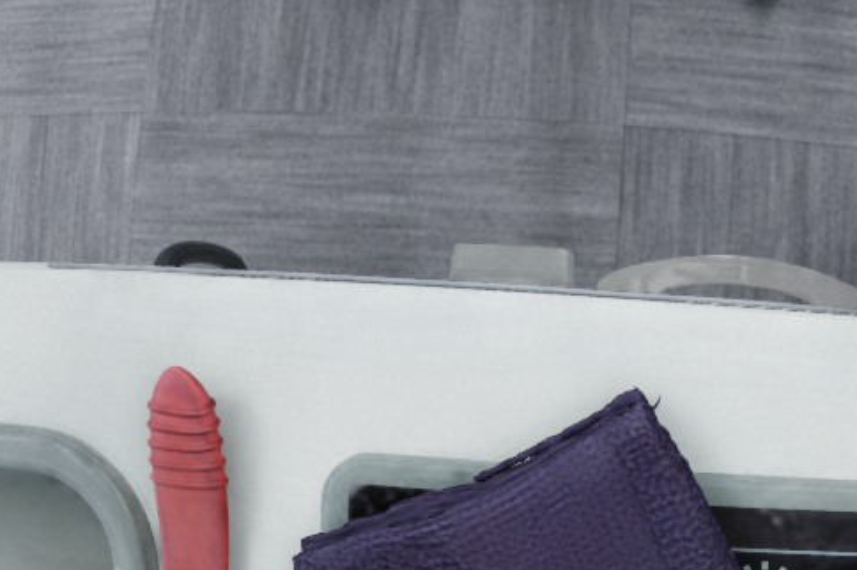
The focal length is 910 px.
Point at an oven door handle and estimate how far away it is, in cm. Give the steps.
Location: (824, 291)
Edge pixels: (621, 269), (853, 286)
Size in the image = √((853 - 621)² + (286 - 269)²) = 233 px
Physical size ≈ 10.3 cm
Distance from the camera = focal length × physical size / size in the image = 910 × 10.3 / 233 = 40.2 cm
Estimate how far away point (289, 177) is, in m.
0.87
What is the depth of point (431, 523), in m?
0.22
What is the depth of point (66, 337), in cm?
23.9
